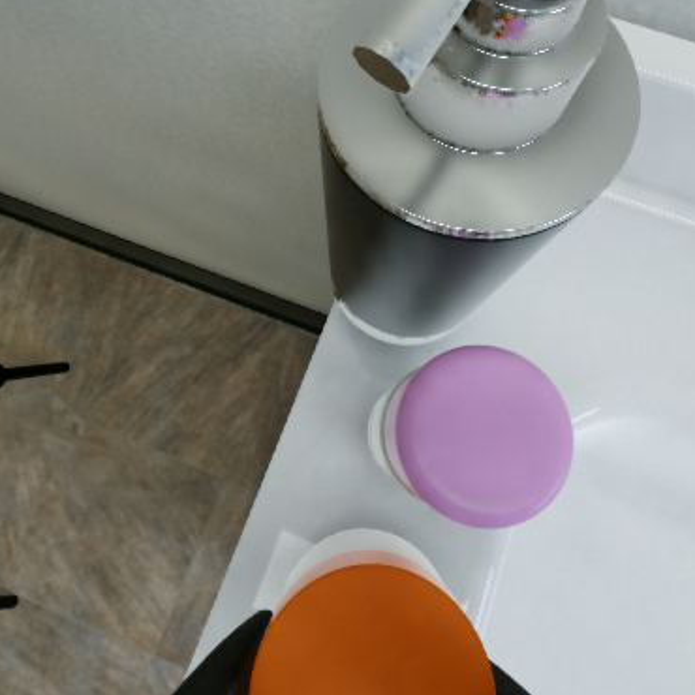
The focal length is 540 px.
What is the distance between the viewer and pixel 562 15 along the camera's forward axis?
0.072 metres

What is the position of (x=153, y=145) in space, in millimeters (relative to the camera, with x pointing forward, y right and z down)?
(472, -176, -188)

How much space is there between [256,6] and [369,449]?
21.4 centimetres

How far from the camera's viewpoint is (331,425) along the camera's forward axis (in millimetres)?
227

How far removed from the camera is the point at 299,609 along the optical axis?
0.142 metres

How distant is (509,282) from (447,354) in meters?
0.130

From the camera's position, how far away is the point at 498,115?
86 mm

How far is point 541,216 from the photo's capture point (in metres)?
0.098

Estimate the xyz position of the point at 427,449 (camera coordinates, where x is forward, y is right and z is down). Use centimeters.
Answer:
(11.3, 1.6, 1.9)

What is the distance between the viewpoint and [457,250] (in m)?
0.107

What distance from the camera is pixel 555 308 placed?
0.763 feet

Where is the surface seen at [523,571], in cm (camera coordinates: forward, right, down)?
(34.4, 10.4, 12.8)

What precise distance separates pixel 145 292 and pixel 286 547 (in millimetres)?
985

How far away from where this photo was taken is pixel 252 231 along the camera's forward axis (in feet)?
2.040

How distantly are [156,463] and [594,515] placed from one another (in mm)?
880

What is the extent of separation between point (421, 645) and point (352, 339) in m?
0.119

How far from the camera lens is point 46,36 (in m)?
0.349
